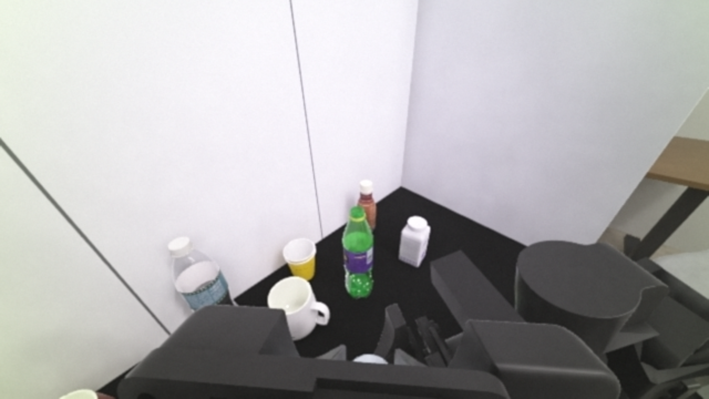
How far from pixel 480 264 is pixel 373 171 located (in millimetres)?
414

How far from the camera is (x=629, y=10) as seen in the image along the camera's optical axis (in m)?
0.398

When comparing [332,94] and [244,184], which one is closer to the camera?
[244,184]

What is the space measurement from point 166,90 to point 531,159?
753mm

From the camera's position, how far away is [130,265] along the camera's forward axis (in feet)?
1.256

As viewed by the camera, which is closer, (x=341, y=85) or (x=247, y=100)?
(x=247, y=100)

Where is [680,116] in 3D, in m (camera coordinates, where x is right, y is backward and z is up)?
(0.551, -0.398, 0.139)

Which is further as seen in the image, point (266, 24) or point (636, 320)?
point (266, 24)

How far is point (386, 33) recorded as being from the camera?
23.92 inches

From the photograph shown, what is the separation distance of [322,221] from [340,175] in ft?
0.471

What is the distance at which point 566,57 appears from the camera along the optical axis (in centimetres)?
47.4

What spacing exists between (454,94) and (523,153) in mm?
242

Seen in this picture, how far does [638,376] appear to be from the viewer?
16.1cm

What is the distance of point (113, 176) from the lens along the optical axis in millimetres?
330

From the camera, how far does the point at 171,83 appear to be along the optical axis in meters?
0.339

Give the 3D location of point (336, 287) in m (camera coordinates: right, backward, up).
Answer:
(-0.045, -0.575, -0.215)

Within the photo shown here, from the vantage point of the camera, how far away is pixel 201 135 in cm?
38.9
